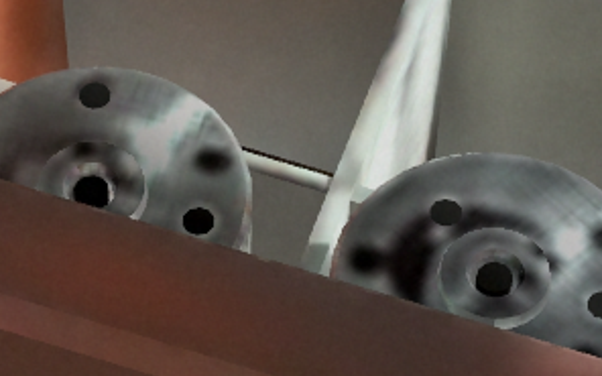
Note to self: check how much farther point (302, 45) is from the camera than point (186, 114). Reply in plain English.
Answer: Depth difference is 2.8 inches.
What is the depth value of point (385, 307)? Reply in plain English.
Answer: Its depth is about 15.2 inches.
Guess how far point (200, 318) is from the lens. Reply in plain English.
Answer: I'd say 15.2 inches.
Tell me: point (177, 362) or point (574, 57), which is nearer the camera? Reply in plain English.
Answer: That would be point (177, 362).
Point (299, 271) closer than 30 inches to the lens? Reply YES or NO.
Answer: YES.
Estimate how far point (574, 57) lies from point (385, 307) in the physical scene. Reply in plain English.
Answer: Approximately 4.6 inches.
